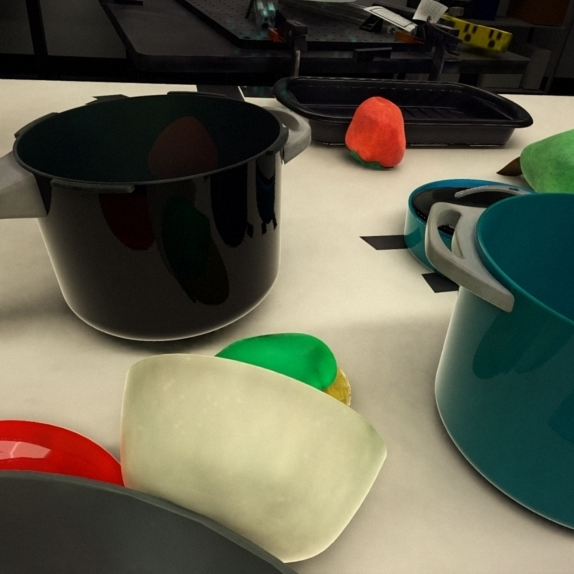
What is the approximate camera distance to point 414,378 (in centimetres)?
24.4

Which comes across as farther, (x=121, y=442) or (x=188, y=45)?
(x=188, y=45)

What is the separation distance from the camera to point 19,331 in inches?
9.77

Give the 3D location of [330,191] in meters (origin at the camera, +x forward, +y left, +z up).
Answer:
(0.410, -0.033, 0.073)

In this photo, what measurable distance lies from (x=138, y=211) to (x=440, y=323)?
166 millimetres

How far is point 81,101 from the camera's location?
21.34 inches

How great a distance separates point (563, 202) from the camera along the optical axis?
0.23 metres

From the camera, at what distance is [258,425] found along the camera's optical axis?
126mm

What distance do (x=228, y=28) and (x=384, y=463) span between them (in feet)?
2.30

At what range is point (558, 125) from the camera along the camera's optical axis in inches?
24.30

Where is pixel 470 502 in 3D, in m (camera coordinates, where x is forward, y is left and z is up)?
(0.193, -0.066, -0.077)

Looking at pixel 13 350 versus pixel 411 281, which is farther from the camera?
pixel 411 281

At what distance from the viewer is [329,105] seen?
1.950ft

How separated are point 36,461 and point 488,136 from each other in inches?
19.13

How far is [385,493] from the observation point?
0.633 ft

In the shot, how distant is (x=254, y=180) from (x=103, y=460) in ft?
0.38

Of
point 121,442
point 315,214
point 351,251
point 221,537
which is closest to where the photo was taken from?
point 221,537
